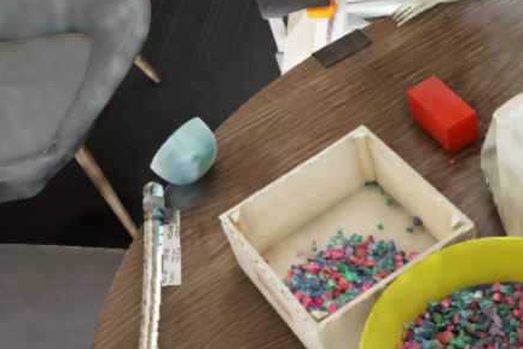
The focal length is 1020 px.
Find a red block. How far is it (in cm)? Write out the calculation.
Pixel: (445, 108)
Endpoints: (414, 86), (471, 141)
Size in the image = √((471 − 414)² + (141 − 86)²) = 79 px
Real size ≈ 6.5 cm
Depth = focal length × real size ÷ size in the image = 1020 × 6.5 ÷ 79 = 83.9 cm
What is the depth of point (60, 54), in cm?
219.8
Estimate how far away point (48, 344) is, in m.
1.62
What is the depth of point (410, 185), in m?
0.75
